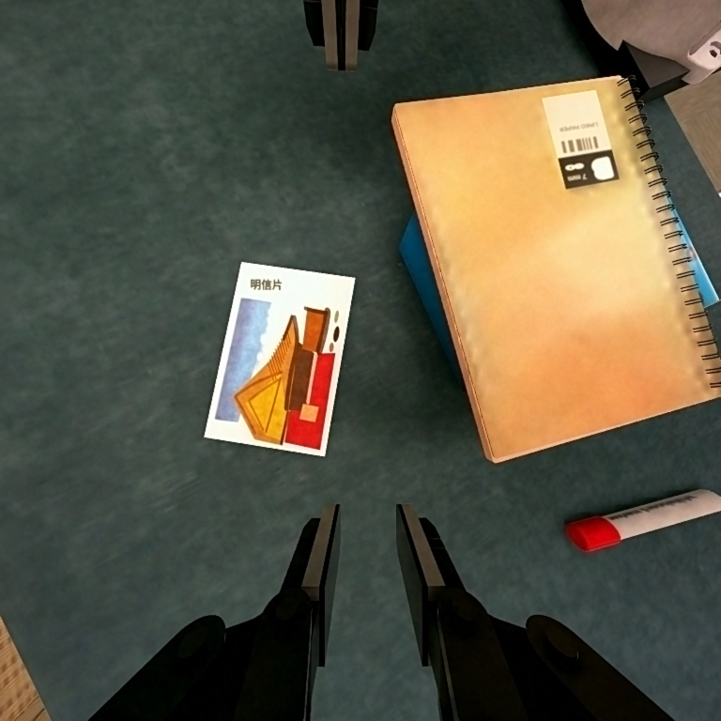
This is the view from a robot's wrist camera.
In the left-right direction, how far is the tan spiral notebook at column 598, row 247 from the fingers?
Around 140 mm right.
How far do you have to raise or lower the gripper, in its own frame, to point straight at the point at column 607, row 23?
The up/down move of the end effector in its own frame that lines it up with the point at column 607, row 23 is 373 mm up.
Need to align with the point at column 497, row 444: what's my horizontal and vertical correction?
72 mm right and 28 mm up, roughly.
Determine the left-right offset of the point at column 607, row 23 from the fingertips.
Best guess: 215 mm right.
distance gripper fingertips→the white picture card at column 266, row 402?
Around 118 mm, I'd say.
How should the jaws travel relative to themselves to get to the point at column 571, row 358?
The fingertips need to go 118 mm right, 76 mm up and 31 mm forward.
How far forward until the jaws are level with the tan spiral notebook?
35 mm or so.
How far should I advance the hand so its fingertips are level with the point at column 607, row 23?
92 mm or so.
